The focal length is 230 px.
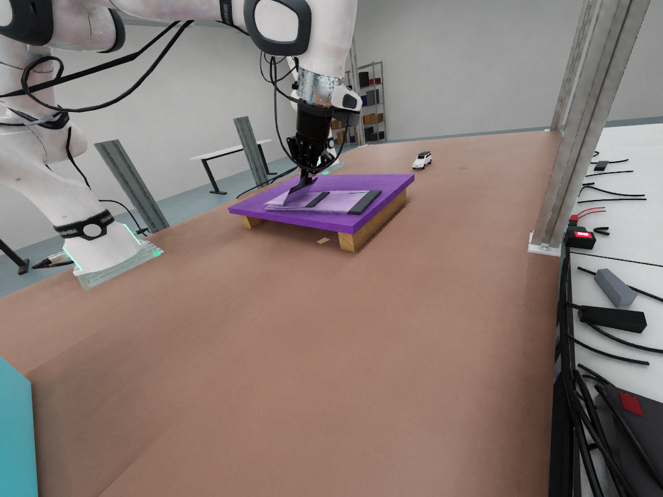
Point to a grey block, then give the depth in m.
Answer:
(611, 281), 0.338 m

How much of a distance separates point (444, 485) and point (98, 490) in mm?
350

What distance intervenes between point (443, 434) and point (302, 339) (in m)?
0.21

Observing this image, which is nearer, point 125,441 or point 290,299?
point 125,441

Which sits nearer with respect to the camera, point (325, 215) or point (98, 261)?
point (325, 215)

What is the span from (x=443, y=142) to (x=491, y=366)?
148.8 cm

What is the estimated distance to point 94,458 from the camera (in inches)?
10.70

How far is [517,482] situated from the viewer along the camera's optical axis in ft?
0.65

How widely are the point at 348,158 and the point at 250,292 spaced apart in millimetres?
1272

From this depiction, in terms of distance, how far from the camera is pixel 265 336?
38.2 cm

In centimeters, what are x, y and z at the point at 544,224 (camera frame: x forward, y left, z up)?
(42.1, -38.6, 4.3)

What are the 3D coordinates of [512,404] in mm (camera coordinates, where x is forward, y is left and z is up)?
(243, -189, -163)

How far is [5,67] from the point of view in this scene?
1.402 ft

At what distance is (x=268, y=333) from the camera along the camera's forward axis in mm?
385

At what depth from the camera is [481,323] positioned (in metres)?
0.33

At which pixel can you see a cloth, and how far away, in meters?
[336,204], 0.583 meters

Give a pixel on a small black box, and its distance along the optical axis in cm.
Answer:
[577, 236], 43.3 cm

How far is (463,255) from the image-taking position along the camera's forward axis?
46.4 centimetres

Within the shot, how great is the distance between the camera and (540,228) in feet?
1.40

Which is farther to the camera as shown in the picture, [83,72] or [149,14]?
[83,72]
